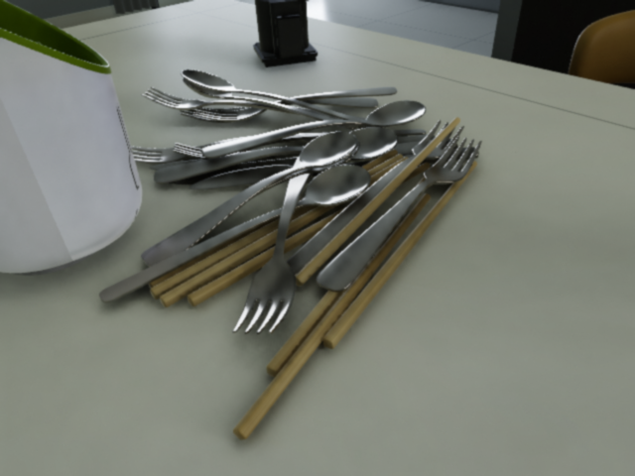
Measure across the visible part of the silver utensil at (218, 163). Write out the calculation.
Physical span ≈ 10.4 cm
Edge pixels: (153, 178), (294, 146)
Span in pixels = √((294 − 153)² + (178 − 146)²) = 145 px
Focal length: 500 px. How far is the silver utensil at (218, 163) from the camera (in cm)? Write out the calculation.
Depth = focal length × physical span ÷ span in pixels = 500 × 10.4 ÷ 145 = 35.9 cm
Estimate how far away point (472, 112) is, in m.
0.440
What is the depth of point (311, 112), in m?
0.415
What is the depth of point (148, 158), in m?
0.388
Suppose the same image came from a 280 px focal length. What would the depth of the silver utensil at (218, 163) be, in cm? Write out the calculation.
Depth = focal length × physical span ÷ span in pixels = 280 × 10.4 ÷ 145 = 20.1 cm
